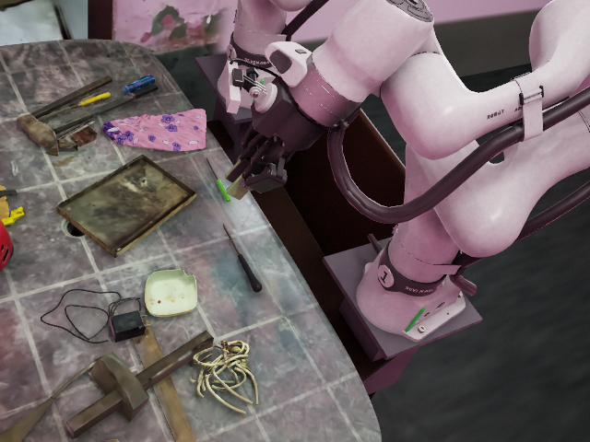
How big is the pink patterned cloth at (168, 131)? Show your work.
Actual span ≈ 21.2 cm
Opposite edges: (110, 138), (205, 128)
Span in pixels = √((205 − 110)² + (138 − 128)²) = 96 px
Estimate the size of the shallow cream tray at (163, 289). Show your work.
Actual span ≈ 9.2 cm
Opposite edges: (144, 292), (197, 292)
Span in pixels = 197 − 144 = 53 px
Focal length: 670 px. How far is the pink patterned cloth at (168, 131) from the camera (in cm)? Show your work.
Distance = focal length × actual span / span in pixels = 670 × 21.2 / 96 = 148.0 cm
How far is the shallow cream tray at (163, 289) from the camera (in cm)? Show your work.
Distance = focal length × actual span / span in pixels = 670 × 9.2 / 53 = 116.3 cm
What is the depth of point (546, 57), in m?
0.833
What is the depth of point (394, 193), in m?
1.463
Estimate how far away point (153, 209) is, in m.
1.329
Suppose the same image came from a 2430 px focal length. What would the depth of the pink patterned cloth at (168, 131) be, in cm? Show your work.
Distance = focal length × actual span / span in pixels = 2430 × 21.2 / 96 = 536.6 cm
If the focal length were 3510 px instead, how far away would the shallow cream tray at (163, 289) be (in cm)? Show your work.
Distance = focal length × actual span / span in pixels = 3510 × 9.2 / 53 = 609.3 cm
